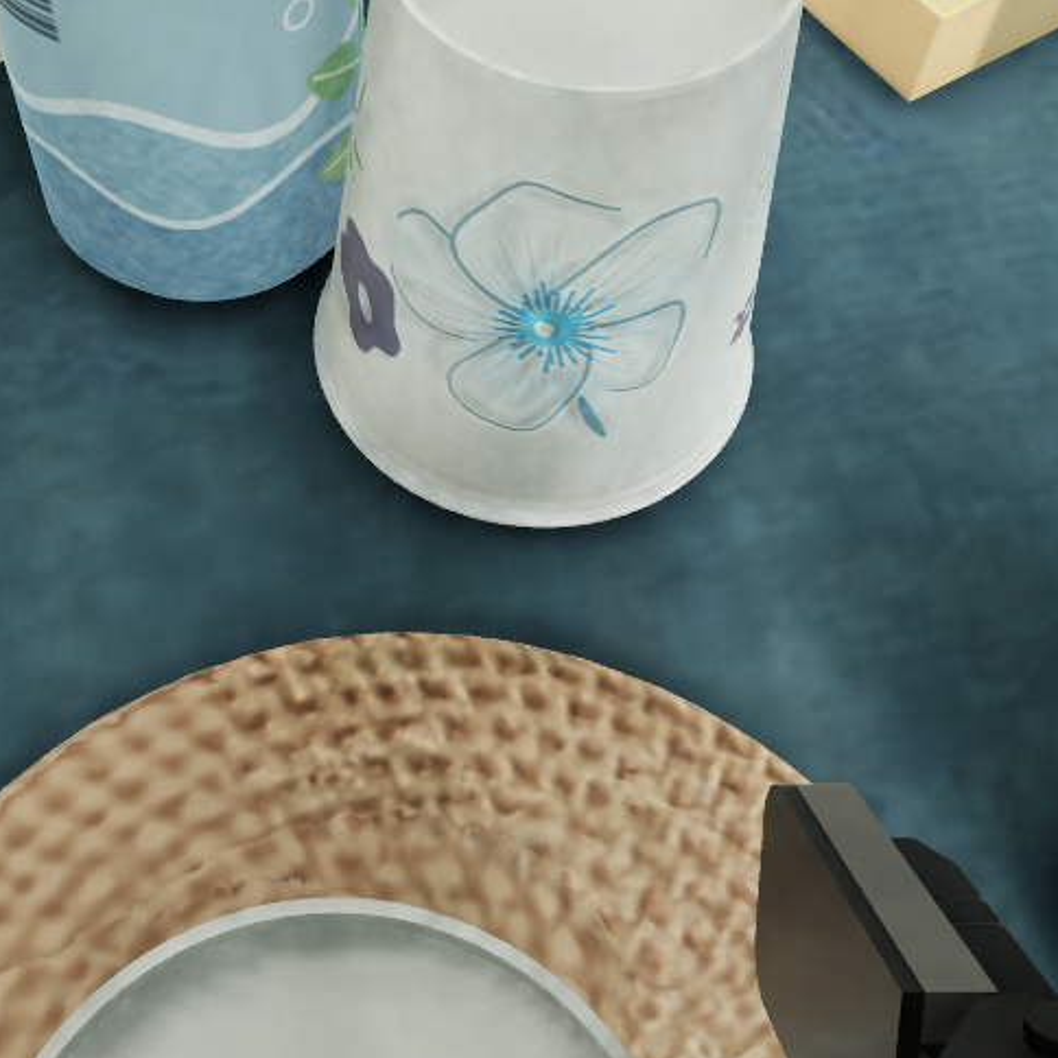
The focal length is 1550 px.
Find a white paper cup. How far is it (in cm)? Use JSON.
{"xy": [554, 250], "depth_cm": 19.7}
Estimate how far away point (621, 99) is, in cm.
17.8
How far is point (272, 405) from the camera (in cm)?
25.5
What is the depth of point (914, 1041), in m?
0.107
